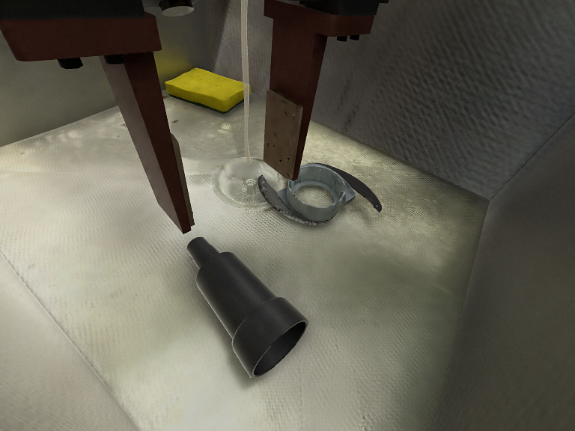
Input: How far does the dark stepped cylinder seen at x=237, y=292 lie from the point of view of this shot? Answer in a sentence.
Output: The dark stepped cylinder seen at x=237, y=292 sits about 17.3 cm away.
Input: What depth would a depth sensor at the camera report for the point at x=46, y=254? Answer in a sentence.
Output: The point at x=46, y=254 sits about 22.1 cm away.
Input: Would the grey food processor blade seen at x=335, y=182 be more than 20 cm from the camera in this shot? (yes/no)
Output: Yes.
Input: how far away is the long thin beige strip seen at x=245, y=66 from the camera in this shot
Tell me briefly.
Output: Somewhere near 24.5 cm.
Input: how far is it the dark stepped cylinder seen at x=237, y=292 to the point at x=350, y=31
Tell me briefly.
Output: Approximately 15.1 cm.
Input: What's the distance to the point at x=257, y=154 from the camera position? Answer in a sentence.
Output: It's roughly 34.5 cm from the lens.
